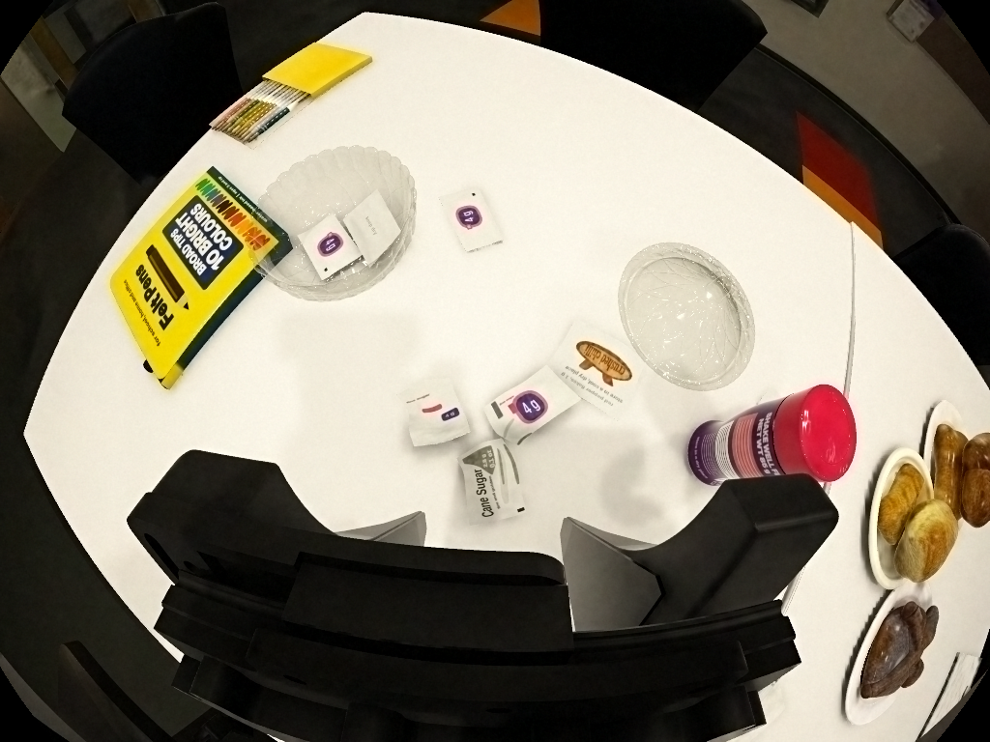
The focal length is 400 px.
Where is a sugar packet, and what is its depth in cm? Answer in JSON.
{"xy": [544, 394], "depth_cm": 25.4}
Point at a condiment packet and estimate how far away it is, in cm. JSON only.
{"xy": [601, 379], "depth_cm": 26.8}
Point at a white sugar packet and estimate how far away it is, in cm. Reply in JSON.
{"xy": [500, 501], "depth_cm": 24.2}
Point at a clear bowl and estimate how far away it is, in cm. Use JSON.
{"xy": [337, 179], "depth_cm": 27.5}
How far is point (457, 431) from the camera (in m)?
0.25
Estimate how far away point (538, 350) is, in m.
0.28
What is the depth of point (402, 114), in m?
0.34
